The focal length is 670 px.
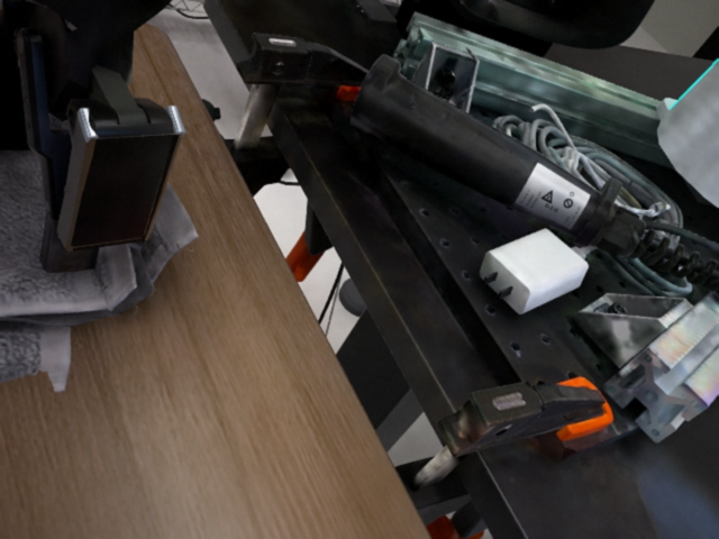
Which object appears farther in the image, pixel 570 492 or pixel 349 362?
pixel 349 362

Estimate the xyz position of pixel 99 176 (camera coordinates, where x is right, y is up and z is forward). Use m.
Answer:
(-0.084, 0.030, 0.218)

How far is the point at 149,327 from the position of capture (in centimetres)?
30.4

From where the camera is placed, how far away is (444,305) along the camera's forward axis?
15.15 inches

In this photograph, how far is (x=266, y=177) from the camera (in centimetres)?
49.2

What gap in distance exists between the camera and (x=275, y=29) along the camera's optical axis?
518mm

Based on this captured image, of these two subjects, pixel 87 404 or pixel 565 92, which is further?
pixel 565 92

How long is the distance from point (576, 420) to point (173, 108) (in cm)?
24.1

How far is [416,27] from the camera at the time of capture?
515 mm

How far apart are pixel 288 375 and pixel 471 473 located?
102 millimetres

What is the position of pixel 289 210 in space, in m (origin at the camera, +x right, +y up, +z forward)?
(-0.155, 0.130, 1.489)

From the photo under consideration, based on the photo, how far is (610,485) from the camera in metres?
0.344

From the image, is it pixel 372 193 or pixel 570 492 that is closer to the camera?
pixel 570 492

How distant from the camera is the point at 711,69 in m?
0.534

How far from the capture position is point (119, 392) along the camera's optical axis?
278 mm

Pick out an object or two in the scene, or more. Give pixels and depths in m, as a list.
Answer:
- white charger (522, 271): 0.372 m

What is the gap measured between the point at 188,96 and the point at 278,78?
58 mm

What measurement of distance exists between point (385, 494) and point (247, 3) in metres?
0.397
